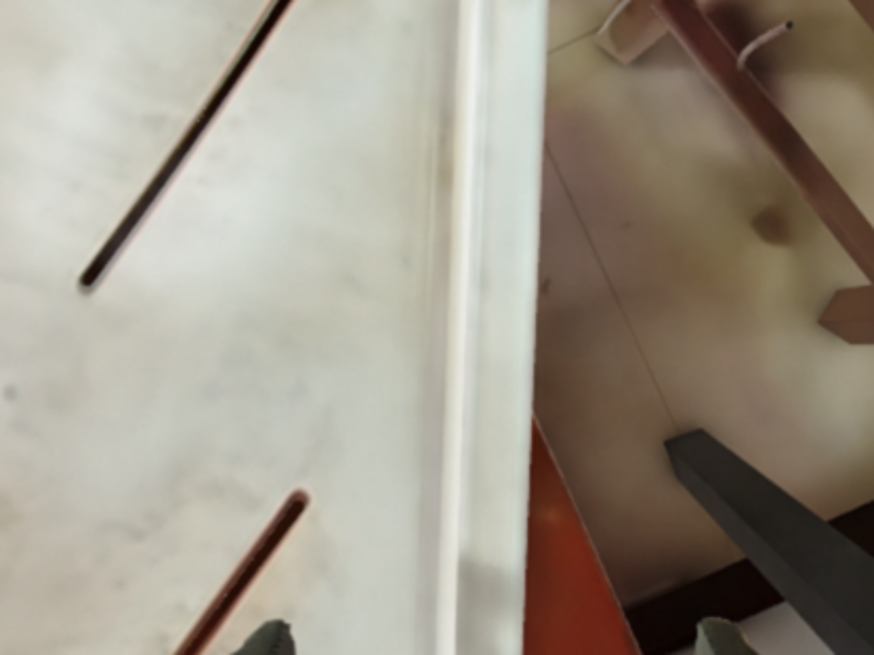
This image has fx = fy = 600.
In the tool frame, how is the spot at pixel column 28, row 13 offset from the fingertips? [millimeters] left: 130 / up: 93 / forward: 116
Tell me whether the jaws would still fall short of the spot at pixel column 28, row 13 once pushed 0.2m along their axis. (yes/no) No.
